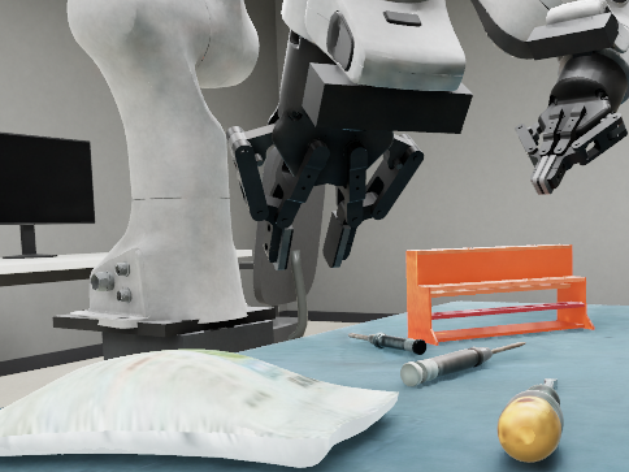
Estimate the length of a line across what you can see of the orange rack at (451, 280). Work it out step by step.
Physical size ≈ 8.7 cm
Edge pixels: (497, 247), (501, 335)
Size in the image = √((501 − 497)² + (335 − 247)²) = 88 px
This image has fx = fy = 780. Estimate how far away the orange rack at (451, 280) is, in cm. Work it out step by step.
Depth = focal length × physical size ÷ size in the image = 780 × 8.7 ÷ 88 = 77.1 cm
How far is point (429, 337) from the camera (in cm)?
72.0
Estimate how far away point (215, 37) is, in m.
0.888
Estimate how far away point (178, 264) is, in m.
0.869
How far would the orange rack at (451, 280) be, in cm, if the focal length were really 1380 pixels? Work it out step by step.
Depth = focal length × physical size ÷ size in the image = 1380 × 8.7 ÷ 88 = 136.4 cm
